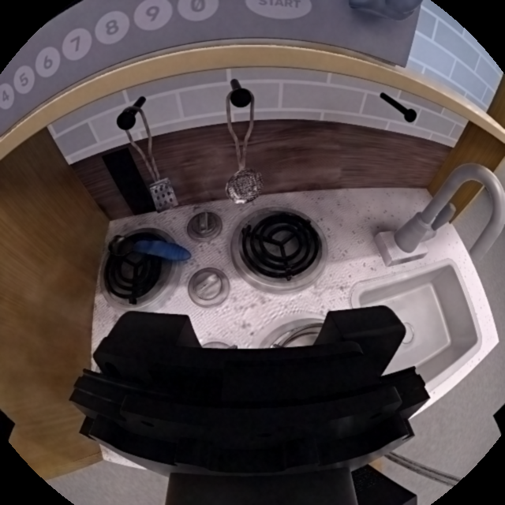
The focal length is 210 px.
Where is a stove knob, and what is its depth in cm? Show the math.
Location: (206, 285)
Edges: (193, 286), (222, 286)
Apparent size = 222 − 193 = 29 px
True size ≈ 3.6 cm
Depth = focal length × true size / apparent size = 210 × 3.6 / 29 = 26.1 cm
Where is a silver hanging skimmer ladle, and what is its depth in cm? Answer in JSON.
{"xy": [228, 188], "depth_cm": 23.6}
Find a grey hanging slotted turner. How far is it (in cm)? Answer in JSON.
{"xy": [171, 204], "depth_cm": 25.6}
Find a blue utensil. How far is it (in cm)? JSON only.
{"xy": [165, 248], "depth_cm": 25.6}
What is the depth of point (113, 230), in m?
0.310
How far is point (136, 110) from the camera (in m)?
0.144
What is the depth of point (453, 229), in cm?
31.1
